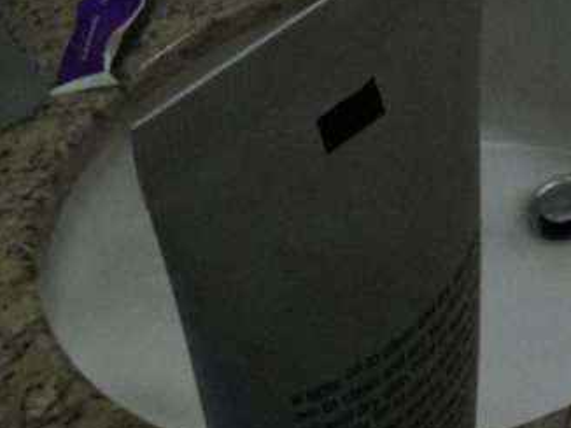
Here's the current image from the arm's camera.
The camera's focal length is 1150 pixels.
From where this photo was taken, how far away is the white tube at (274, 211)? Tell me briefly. 4.8 inches.
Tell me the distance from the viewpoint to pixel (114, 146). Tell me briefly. It's roughly 29.5 inches from the lens.
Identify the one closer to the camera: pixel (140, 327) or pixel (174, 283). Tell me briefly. I'd say pixel (174, 283).
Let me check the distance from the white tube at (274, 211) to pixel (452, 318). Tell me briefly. Close to 1.5 inches.
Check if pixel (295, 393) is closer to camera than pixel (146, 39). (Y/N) Y.
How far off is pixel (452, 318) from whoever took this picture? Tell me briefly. The camera is 5.9 inches from pixel (452, 318).
